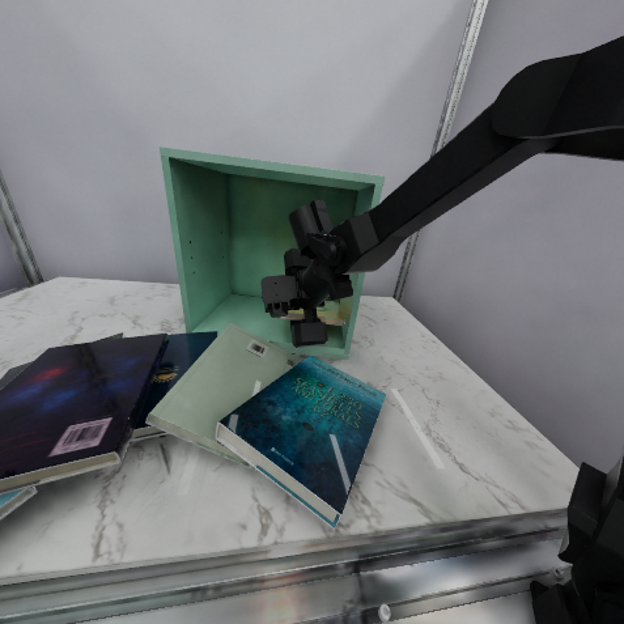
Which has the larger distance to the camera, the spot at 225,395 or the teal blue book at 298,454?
The spot at 225,395 is further.

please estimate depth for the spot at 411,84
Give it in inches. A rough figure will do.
Roughly 27 inches from the viewpoint.

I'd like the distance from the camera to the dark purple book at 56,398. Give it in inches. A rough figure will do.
It's about 11 inches away.

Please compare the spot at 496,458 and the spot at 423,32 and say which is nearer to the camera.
It looks like the spot at 496,458 is nearer.

